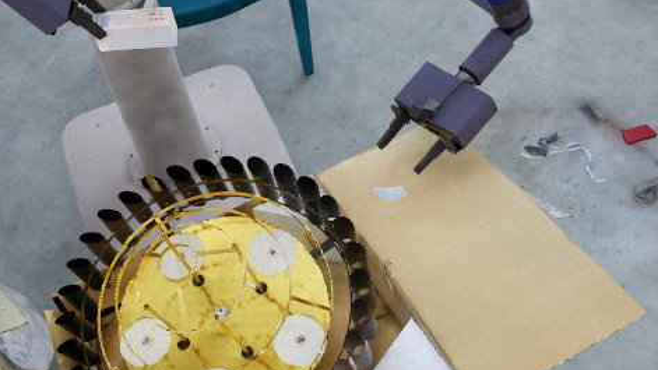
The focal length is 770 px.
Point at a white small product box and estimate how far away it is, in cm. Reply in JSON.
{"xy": [162, 23], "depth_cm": 114.1}
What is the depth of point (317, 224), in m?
1.30
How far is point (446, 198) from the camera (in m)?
1.27
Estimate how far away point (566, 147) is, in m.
2.27
